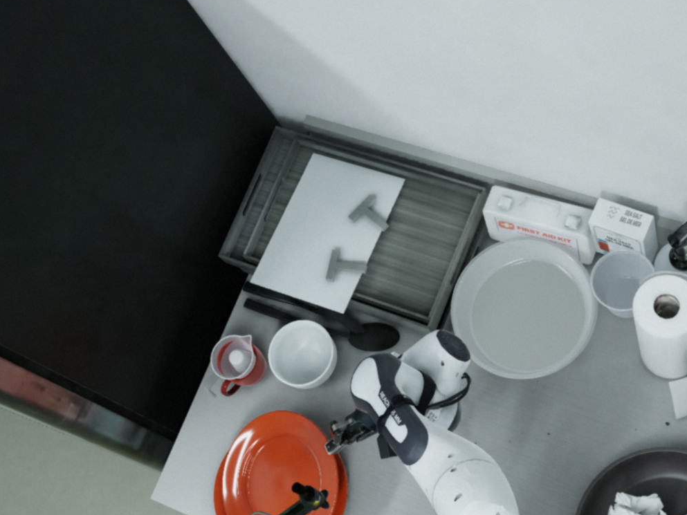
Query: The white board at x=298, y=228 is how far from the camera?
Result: around 2.42 m
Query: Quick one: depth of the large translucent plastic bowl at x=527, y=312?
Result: around 2.30 m
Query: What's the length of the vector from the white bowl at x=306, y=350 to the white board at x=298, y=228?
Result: around 0.24 m
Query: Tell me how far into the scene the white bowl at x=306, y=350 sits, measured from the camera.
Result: around 2.41 m
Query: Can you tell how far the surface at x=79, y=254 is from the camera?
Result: around 2.05 m
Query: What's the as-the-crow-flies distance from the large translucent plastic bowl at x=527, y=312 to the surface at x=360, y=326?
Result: around 0.32 m
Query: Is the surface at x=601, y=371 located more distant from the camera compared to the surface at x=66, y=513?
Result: no
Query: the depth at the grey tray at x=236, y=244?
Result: around 2.48 m
